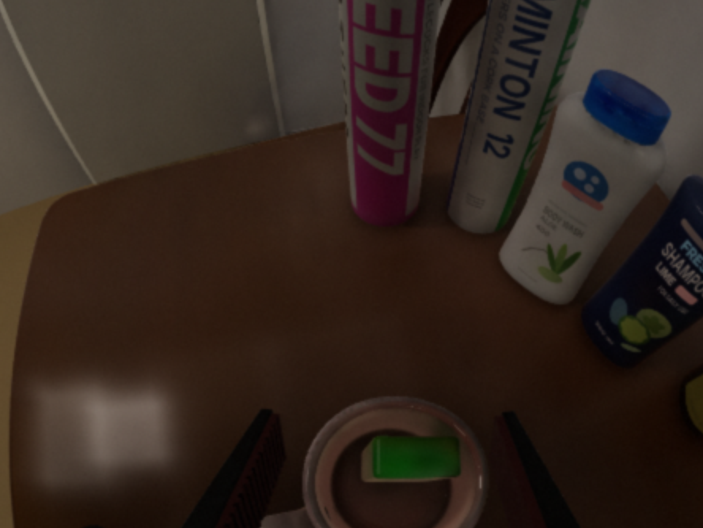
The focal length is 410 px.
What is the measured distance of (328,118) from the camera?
158.9 cm

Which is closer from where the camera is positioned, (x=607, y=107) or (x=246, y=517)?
(x=246, y=517)

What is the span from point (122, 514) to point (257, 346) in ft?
0.631

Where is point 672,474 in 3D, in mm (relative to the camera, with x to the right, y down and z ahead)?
(265, 190, 244)

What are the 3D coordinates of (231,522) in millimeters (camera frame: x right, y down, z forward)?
(-34, 69, 94)

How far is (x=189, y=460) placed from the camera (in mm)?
288

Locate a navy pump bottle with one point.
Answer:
(661, 279)

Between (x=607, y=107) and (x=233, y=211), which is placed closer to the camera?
(x=607, y=107)

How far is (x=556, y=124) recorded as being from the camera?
0.765ft

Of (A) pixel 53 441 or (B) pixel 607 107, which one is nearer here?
(B) pixel 607 107

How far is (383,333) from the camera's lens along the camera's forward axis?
1.116 ft

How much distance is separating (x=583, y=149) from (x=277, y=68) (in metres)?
1.347

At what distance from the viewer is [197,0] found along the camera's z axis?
3.415ft

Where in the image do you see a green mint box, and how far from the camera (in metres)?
(420, 451), 0.199 metres

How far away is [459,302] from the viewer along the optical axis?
0.351 meters

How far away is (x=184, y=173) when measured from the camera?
45.3cm

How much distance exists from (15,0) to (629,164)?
1.579m

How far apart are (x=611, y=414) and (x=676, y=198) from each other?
190 mm

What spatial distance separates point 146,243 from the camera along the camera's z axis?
1.319 feet

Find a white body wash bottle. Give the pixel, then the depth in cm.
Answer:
(619, 149), 20.0 cm
